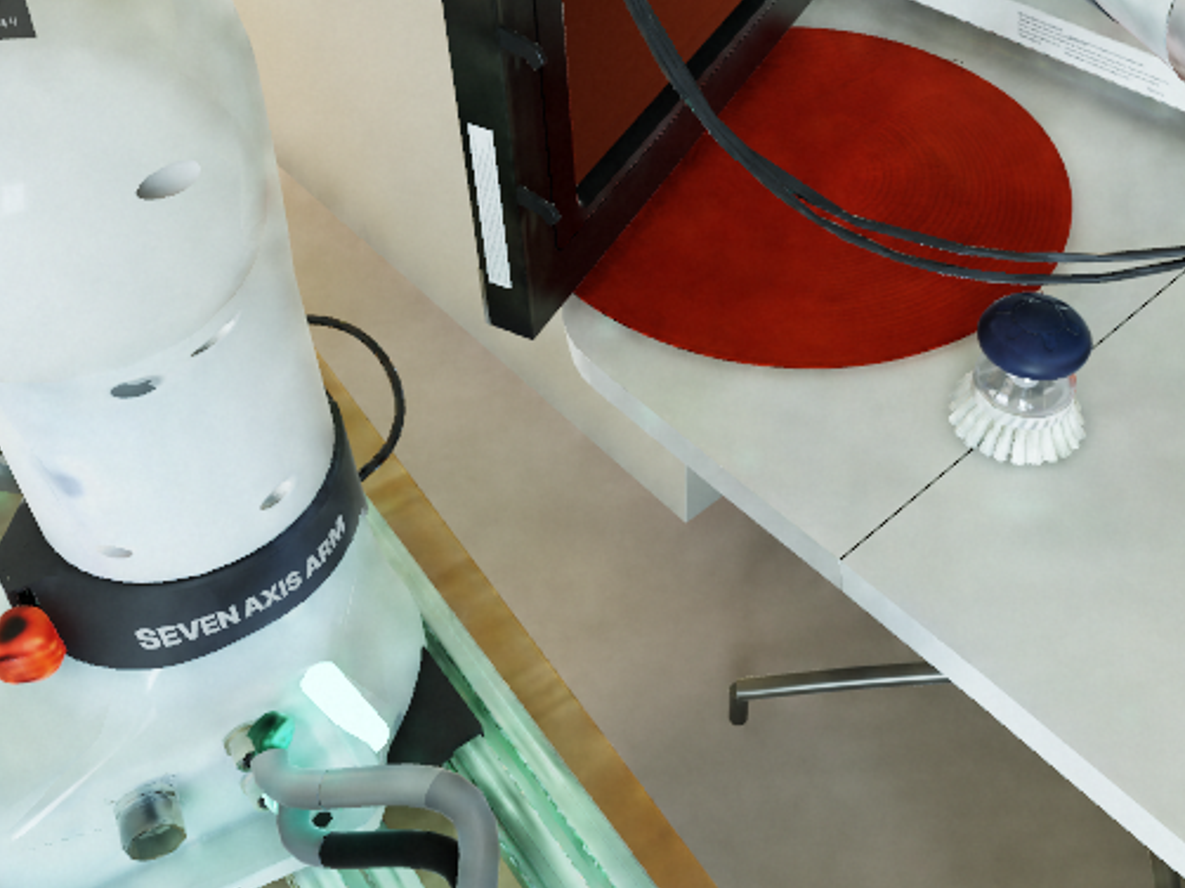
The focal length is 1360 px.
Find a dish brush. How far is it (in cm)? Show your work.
Location: (999, 397)
Edge pixels: (1013, 462), (1027, 293)
Size in pixels = √((1027 − 1013)² + (462 − 293)²) = 170 px
Physical size ≈ 9.3 cm
Distance from the camera = focal length × physical size ÷ size in pixels = 1360 × 9.3 ÷ 170 = 74.4 cm
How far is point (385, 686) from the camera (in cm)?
55.5
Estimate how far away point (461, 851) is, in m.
0.44
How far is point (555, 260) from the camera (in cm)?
79.2
